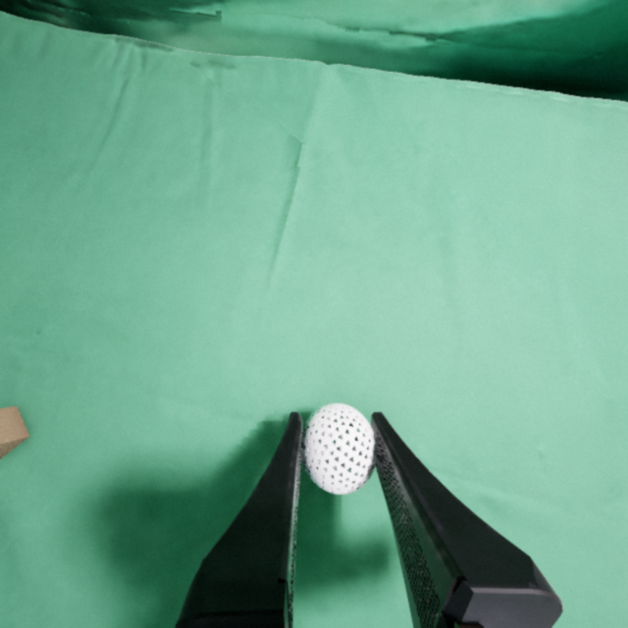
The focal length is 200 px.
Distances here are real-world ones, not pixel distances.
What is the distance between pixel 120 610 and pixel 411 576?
206 mm

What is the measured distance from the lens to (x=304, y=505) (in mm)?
141

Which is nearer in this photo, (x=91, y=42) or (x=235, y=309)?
(x=235, y=309)

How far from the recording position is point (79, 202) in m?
0.206

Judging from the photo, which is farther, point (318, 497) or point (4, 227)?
point (4, 227)

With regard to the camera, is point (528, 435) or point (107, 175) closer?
point (528, 435)

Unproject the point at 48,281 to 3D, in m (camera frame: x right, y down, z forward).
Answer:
(-0.249, -0.031, 0.189)

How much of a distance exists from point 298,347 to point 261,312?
0.044 m

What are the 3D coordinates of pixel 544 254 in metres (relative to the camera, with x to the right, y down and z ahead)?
(0.192, -0.050, 0.168)

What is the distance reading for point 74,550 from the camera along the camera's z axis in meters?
0.143

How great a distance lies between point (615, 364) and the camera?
0.148 m

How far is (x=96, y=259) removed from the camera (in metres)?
0.192

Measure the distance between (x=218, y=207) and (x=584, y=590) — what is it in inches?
15.10

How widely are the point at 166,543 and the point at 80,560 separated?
0.202ft

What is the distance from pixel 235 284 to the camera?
17.8 cm

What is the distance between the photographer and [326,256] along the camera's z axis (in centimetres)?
17.9

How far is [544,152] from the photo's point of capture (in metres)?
0.183

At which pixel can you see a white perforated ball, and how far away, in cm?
(322, 452), 12.1 cm
